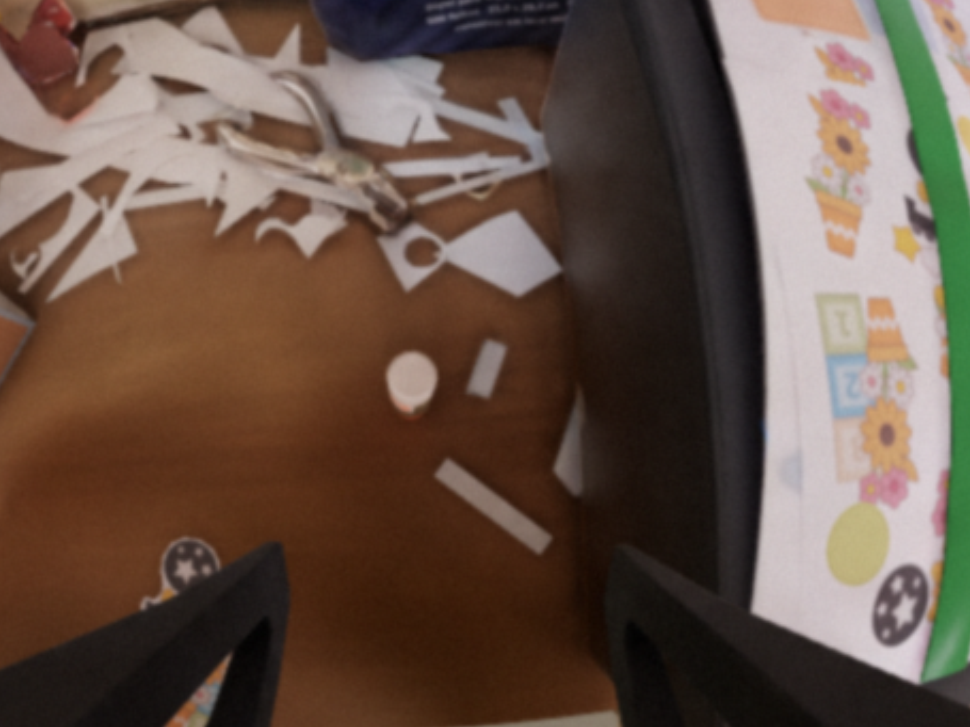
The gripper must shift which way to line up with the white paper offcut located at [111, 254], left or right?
left
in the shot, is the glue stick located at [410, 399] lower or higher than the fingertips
Higher.
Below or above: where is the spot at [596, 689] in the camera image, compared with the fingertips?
Below.
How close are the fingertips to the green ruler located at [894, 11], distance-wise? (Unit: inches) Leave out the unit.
10.6
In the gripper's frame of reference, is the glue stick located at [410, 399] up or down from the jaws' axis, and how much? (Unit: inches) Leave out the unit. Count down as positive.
0.6
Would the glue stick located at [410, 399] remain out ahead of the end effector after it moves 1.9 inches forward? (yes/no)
Yes.
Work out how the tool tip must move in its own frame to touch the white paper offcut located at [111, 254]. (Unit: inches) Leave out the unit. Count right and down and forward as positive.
(-7.2, -1.1, 8.7)
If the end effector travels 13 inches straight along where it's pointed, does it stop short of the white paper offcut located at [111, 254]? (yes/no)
No.
